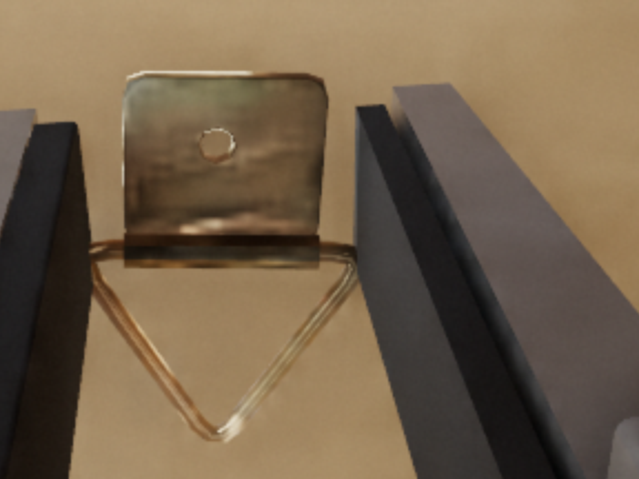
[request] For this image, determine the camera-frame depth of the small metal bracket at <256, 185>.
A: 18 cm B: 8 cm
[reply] B
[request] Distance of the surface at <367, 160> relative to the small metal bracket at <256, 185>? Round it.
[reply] 1 cm
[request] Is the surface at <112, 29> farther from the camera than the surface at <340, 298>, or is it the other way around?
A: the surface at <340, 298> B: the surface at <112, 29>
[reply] B
